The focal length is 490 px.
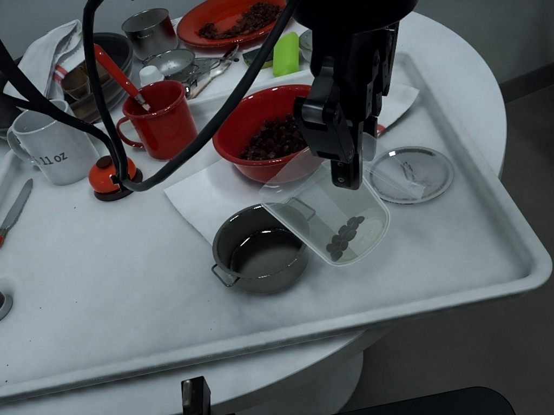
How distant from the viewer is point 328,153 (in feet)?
1.019

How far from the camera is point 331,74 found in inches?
10.73

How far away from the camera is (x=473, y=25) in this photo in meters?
1.513

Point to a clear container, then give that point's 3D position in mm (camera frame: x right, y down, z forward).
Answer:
(350, 218), at (57, 9, 382)

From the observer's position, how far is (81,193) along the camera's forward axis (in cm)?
69.6

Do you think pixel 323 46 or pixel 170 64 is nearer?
pixel 323 46

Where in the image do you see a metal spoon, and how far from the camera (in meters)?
(223, 65), 0.876 meters

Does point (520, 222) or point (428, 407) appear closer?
point (428, 407)

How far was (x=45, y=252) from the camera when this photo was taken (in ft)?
2.040

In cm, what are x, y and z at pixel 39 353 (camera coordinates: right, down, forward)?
(-24.6, 15.1, 51.0)

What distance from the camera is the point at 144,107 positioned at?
2.294 ft

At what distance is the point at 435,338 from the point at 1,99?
1.136 meters

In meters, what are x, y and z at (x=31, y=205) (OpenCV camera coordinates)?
(-0.350, -0.003, 0.702)

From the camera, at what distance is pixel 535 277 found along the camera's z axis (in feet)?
1.360

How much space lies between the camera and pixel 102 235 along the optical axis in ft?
2.037

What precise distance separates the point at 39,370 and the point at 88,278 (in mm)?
114

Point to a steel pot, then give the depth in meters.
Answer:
[261,257], 0.532 meters

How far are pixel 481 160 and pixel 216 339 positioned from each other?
0.332 metres

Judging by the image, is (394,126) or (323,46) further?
(394,126)

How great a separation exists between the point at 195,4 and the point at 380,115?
75.1cm
